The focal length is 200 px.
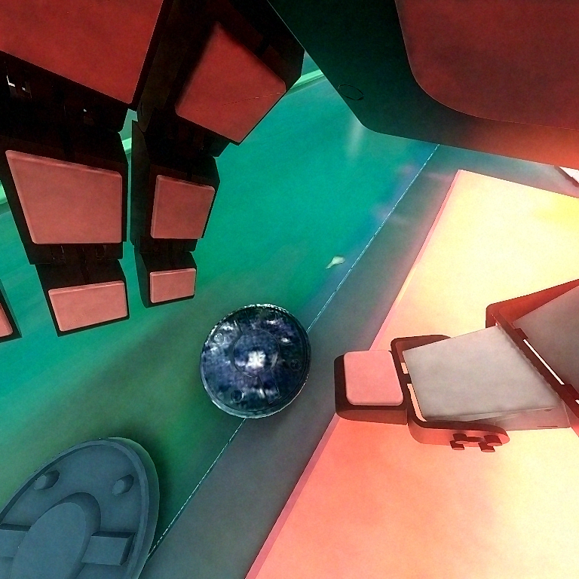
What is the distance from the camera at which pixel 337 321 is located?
15.7 centimetres

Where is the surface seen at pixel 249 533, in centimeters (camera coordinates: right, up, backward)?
(-2.0, -11.8, -9.6)

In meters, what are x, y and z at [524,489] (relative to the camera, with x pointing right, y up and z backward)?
(0.118, -0.101, -0.100)

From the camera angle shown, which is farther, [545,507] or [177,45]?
[545,507]

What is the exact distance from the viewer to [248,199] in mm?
254

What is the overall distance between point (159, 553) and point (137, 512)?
0.089 ft

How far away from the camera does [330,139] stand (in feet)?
1.16

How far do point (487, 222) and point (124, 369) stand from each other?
0.36 meters

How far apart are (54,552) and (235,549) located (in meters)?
0.07

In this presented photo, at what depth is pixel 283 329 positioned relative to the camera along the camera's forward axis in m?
0.13

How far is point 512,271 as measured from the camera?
176mm

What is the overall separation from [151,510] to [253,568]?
52mm

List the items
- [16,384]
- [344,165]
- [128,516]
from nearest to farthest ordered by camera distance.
[128,516] → [16,384] → [344,165]

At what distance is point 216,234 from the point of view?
0.716ft

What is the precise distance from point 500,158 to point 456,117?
0.43 meters

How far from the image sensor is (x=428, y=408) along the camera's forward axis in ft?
0.23

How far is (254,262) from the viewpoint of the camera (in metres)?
0.19

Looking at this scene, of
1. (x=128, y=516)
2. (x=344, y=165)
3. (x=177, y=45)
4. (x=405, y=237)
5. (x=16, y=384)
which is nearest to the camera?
(x=177, y=45)

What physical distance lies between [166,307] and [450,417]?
0.622 feet

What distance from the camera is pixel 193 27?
0.144ft

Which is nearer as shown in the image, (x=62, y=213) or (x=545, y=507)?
(x=62, y=213)

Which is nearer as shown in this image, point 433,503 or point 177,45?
point 177,45

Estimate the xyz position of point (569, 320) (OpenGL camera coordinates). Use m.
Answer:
(0.085, -0.010, -0.060)
